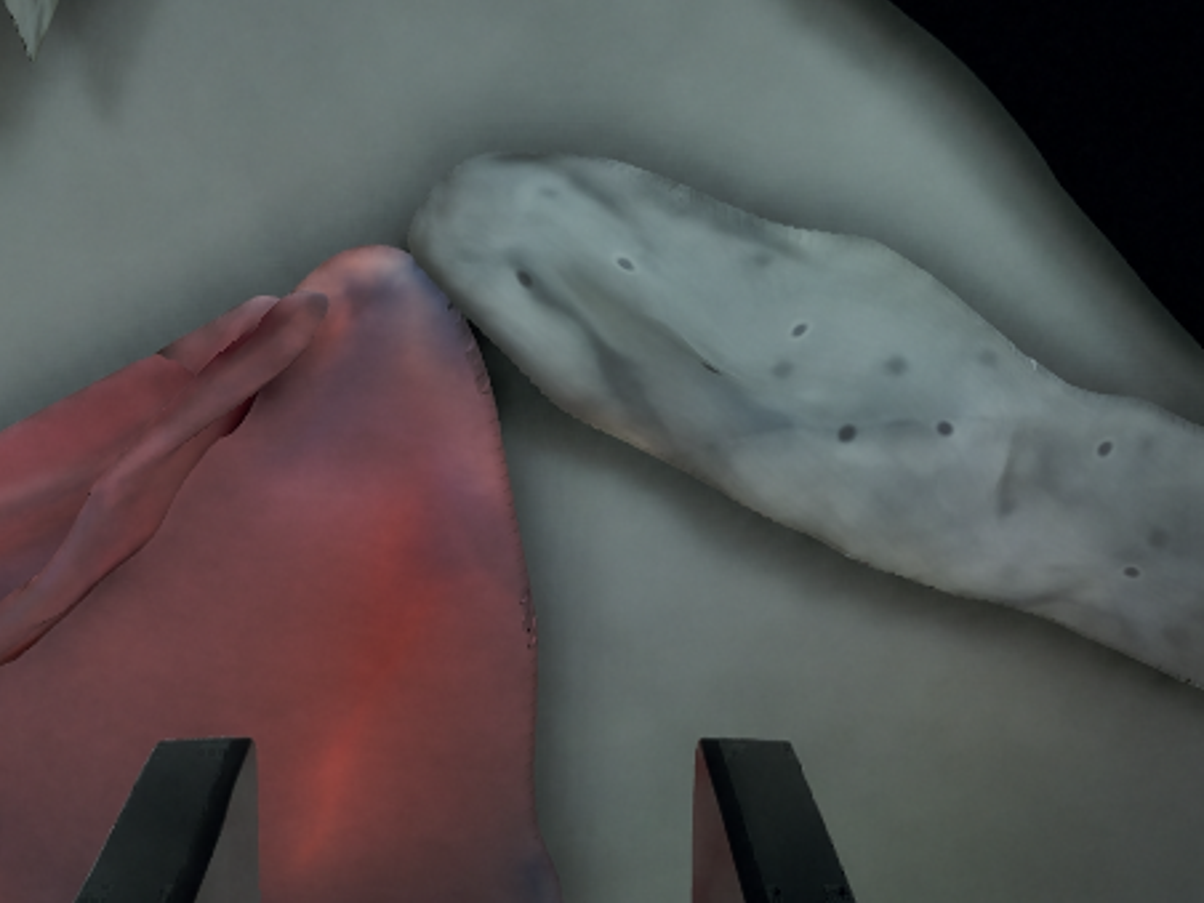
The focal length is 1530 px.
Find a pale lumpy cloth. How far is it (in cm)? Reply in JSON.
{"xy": [914, 424], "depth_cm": 16.2}
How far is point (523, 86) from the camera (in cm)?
16.6
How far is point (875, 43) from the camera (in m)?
0.17
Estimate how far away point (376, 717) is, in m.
0.17
